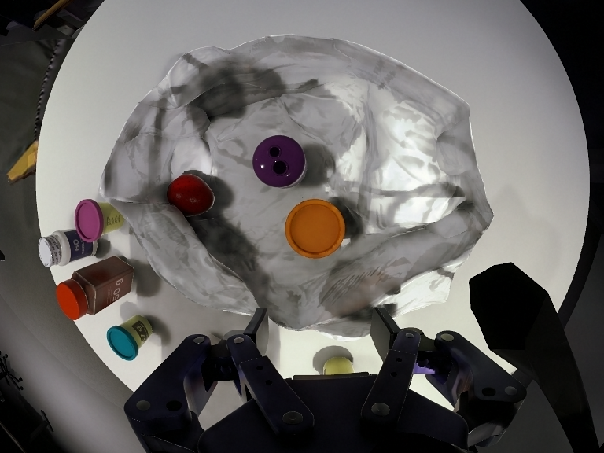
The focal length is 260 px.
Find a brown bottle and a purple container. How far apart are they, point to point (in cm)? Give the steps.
Brown bottle: at (96, 289), depth: about 21.0 cm
Purple container: at (285, 165), depth: about 20.0 cm
Difference in the image plane: about 24.1 cm
Depth difference = 21.0 - 20.0 = 1.0 cm
Straight-line distance = sqrt(difference in the image plane^2 + depth difference^2) = sqrt(24.1^2 + 1.0^2) = 24.1 cm
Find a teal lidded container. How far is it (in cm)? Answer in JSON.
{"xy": [139, 333], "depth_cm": 26.7}
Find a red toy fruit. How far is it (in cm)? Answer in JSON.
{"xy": [188, 194], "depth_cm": 22.5}
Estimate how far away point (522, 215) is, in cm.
26.0
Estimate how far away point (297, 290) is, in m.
0.24
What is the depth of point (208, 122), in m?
0.24
